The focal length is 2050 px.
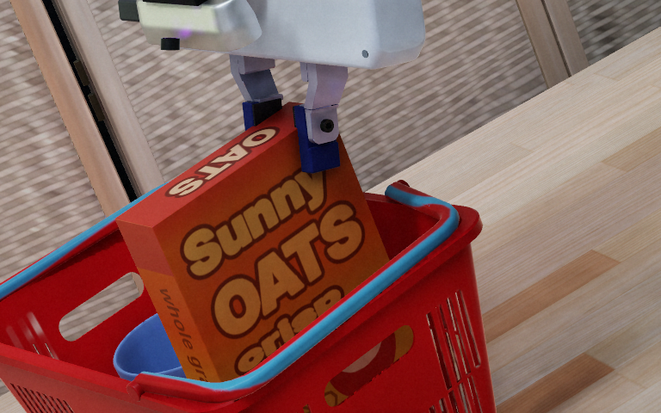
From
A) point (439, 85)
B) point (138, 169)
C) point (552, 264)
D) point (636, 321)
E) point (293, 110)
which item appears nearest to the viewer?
point (293, 110)

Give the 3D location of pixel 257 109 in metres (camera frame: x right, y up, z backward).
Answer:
(-0.040, 0.053, -1.124)

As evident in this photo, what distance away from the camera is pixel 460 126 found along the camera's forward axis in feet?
5.38

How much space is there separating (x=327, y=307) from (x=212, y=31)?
17.9 cm

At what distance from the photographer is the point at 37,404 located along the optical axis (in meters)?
1.23

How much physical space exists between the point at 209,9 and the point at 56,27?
69.71 inches

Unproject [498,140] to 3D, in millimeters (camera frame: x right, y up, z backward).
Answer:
(130, 51, -1581)

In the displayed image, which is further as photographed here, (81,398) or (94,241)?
(94,241)

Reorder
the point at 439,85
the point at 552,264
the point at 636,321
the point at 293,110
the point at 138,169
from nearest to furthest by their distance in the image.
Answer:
1. the point at 293,110
2. the point at 636,321
3. the point at 552,264
4. the point at 138,169
5. the point at 439,85

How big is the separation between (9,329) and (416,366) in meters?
0.28

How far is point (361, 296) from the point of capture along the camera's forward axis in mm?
1065

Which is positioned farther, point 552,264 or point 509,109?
point 509,109

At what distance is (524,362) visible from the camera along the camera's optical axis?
1.26 metres

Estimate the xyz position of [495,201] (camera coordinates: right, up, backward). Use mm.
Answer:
(120, 3, -1484)

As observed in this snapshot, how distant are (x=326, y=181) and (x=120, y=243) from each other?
8.91 inches

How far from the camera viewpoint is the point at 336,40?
1043 mm

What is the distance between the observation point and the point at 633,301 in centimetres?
128.0

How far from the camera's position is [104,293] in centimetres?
154.1

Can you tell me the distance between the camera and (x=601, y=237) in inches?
54.04

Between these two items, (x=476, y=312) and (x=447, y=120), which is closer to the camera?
(x=476, y=312)

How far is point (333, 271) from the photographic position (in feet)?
3.70

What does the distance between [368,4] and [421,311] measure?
0.18 meters

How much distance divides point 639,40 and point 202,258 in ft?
2.25
